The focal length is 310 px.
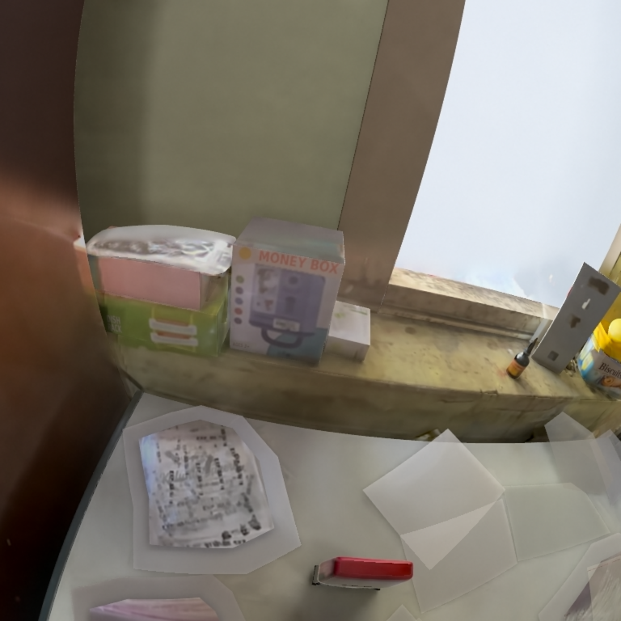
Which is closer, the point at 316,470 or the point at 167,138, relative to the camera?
the point at 316,470

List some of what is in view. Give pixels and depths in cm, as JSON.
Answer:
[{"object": "flat translucent sheet", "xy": [483, 560], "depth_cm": 26.7}, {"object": "gray metal bracket", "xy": [585, 318], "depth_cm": 44.3}, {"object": "red stamp", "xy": [388, 576], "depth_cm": 19.4}, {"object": "toy box", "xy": [280, 272], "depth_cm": 35.9}, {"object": "translucent white sheet", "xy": [585, 471], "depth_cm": 36.6}]

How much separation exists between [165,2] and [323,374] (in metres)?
0.626

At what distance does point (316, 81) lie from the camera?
0.357 m

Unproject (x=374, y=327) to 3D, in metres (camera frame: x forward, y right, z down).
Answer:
(0.534, 0.111, 0.030)

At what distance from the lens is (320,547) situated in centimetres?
28.3

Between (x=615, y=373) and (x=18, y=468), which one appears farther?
(x=615, y=373)

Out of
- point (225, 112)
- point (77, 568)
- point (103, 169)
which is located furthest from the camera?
point (103, 169)

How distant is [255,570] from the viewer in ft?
0.817

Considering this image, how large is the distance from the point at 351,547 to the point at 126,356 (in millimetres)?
428

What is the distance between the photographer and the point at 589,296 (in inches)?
16.78

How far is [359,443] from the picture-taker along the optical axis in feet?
1.343

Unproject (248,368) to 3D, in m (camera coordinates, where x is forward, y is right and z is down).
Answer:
(0.435, -0.088, 0.082)

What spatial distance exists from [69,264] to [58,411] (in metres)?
0.177

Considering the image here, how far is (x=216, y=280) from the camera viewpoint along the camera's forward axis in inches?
15.65

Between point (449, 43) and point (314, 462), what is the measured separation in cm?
60.8

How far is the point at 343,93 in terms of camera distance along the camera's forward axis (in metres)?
0.365

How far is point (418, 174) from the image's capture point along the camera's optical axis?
1.377 ft
